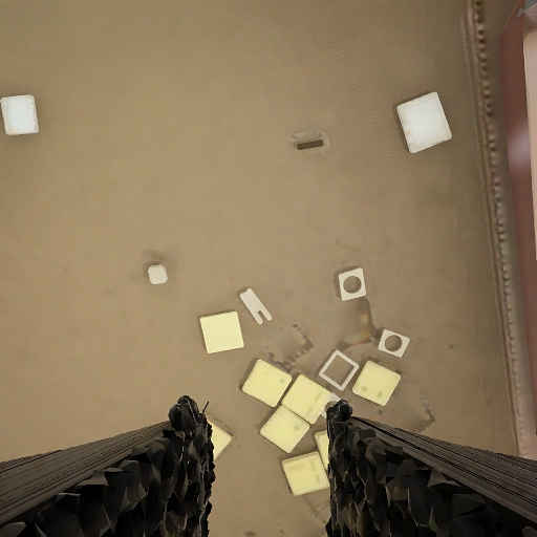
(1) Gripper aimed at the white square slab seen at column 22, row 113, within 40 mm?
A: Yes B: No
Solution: B: No
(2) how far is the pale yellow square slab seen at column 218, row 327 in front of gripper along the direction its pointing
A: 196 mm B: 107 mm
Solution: B: 107 mm
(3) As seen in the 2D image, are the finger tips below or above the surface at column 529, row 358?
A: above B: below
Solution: B: below
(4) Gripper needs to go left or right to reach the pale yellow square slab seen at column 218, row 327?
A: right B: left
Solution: B: left
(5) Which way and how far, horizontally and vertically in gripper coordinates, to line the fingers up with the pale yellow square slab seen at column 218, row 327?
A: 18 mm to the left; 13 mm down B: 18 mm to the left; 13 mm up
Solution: A: 18 mm to the left; 13 mm down
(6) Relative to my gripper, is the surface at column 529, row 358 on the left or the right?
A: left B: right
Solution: B: right
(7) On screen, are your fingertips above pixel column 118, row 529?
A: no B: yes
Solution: B: yes
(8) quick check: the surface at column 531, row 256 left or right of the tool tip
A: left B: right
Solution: B: right
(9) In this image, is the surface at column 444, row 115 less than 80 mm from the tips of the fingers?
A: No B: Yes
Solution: A: No
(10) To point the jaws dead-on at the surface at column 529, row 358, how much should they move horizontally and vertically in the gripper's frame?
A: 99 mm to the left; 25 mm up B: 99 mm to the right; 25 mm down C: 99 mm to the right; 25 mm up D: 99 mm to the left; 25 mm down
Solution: B: 99 mm to the right; 25 mm down
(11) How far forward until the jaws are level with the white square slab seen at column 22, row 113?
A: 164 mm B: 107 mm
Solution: B: 107 mm
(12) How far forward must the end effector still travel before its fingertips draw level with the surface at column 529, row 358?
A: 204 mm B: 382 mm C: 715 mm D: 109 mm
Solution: D: 109 mm
